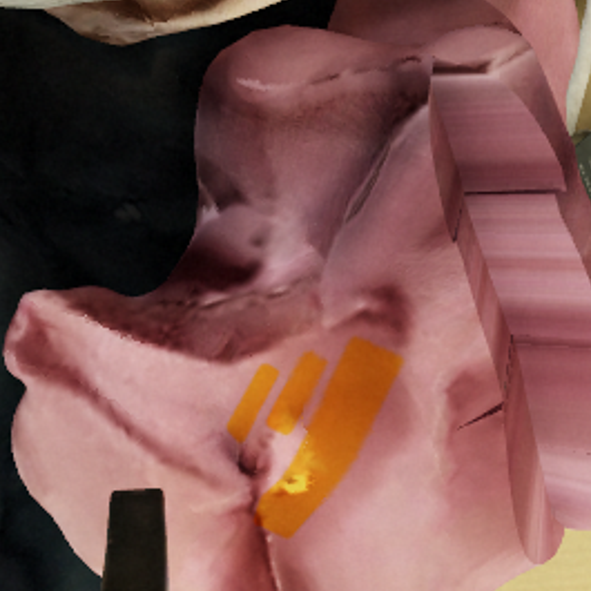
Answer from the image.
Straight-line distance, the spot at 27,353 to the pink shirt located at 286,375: 5.5 cm.
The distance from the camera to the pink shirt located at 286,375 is 25.9 cm.
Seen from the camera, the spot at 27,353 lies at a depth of 25.5 cm.
